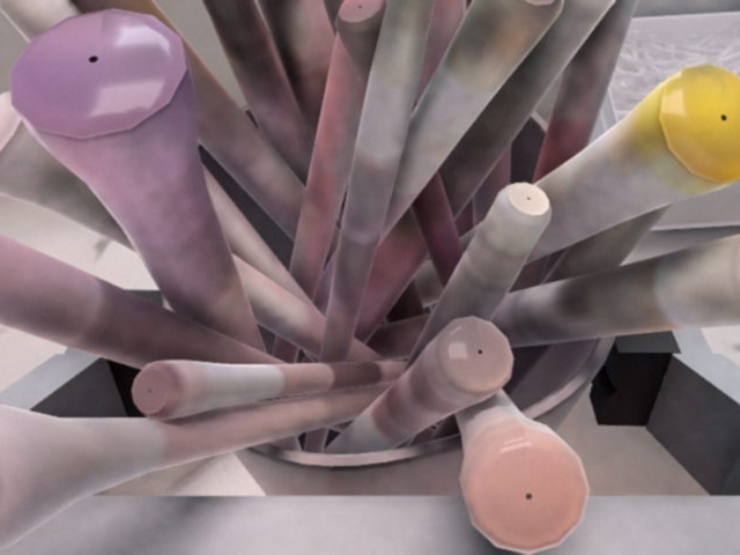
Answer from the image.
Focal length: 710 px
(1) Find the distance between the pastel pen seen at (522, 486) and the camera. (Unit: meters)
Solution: 0.056 m.
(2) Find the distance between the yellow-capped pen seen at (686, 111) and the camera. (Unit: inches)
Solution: 2.5 in.
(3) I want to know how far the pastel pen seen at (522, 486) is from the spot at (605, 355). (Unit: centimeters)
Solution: 4.8 cm.
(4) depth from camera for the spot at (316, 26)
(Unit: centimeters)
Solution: 10.8 cm.
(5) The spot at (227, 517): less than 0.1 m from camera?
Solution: Yes.
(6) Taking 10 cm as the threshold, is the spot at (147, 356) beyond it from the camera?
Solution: No.
